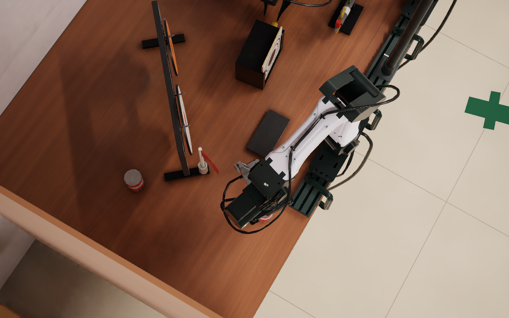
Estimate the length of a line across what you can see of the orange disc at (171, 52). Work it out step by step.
Real size: about 14.0 cm
Edges: (164, 18), (176, 76)
Apparent size = sqrt((176 - 164)^2 + (76 - 18)^2) = 59 px
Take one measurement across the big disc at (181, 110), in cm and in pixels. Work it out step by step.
Real size: about 16.8 cm
Edges: (176, 84), (191, 155)
Apparent size = sqrt((191 - 176)^2 + (155 - 84)^2) = 73 px
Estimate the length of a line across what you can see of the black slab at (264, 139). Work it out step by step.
Real size: about 12.3 cm
Edges: (256, 154), (280, 114)
Apparent size = sqrt((280 - 256)^2 + (154 - 114)^2) = 47 px
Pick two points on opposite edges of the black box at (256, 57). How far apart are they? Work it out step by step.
Real size: about 16.3 cm
Edges: (245, 83), (272, 25)
Apparent size = sqrt((272 - 245)^2 + (83 - 25)^2) = 64 px
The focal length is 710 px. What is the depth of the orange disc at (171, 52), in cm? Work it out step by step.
Distance from the camera = focal length * real size / apparent size = 710 * 14.0 / 59 = 168.5 cm
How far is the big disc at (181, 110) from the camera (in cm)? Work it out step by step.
Distance from the camera = focal length * real size / apparent size = 710 * 16.8 / 73 = 163.4 cm
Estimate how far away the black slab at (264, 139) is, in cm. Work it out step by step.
Distance from the camera = focal length * real size / apparent size = 710 * 12.3 / 47 = 185.8 cm
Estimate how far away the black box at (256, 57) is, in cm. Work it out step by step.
Distance from the camera = focal length * real size / apparent size = 710 * 16.3 / 64 = 180.8 cm
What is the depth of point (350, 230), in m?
2.538
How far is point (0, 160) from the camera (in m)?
1.784
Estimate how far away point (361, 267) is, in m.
2.499
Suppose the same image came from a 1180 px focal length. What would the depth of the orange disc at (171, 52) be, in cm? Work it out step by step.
Distance from the camera = focal length * real size / apparent size = 1180 * 14.0 / 59 = 280.0 cm
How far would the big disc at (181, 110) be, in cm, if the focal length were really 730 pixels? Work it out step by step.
Distance from the camera = focal length * real size / apparent size = 730 * 16.8 / 73 = 168.0 cm
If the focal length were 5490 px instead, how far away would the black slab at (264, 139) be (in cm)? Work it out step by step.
Distance from the camera = focal length * real size / apparent size = 5490 * 12.3 / 47 = 1436.7 cm
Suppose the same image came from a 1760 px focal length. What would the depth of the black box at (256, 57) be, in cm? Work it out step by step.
Distance from the camera = focal length * real size / apparent size = 1760 * 16.3 / 64 = 448.2 cm
